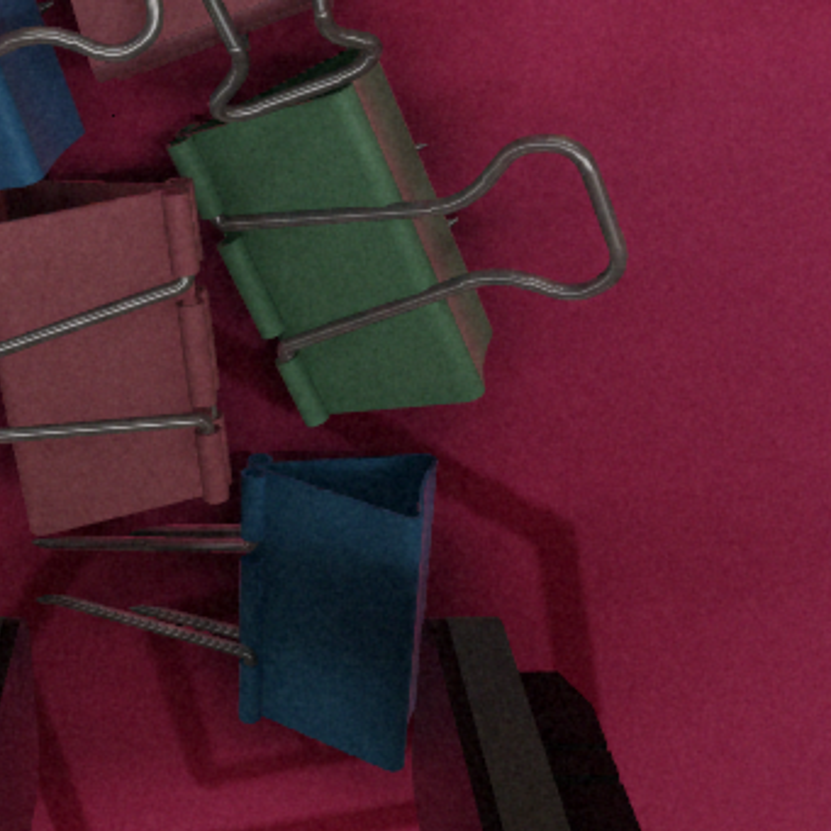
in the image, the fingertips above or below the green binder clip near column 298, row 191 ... below
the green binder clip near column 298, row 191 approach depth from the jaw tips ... 1.8 centimetres
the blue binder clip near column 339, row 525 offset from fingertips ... right: 1.2 centimetres, up: 1.2 centimetres and forward: 1.8 centimetres
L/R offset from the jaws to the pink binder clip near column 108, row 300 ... left: 1.1 centimetres
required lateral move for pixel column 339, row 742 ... right
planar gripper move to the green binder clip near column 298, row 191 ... right: 0.7 centimetres and up: 4.6 centimetres
